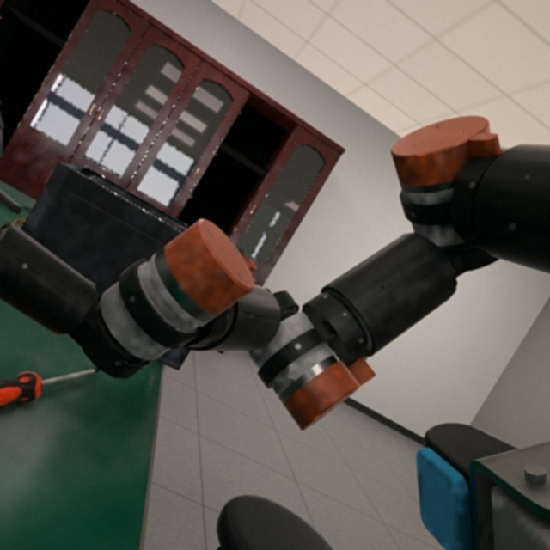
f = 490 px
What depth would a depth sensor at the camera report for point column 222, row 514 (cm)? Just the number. 103.9
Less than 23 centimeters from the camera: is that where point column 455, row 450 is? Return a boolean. True
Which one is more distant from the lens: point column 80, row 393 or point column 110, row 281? point column 110, row 281
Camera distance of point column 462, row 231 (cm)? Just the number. 58.0
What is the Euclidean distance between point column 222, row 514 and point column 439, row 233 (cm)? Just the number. 76.5
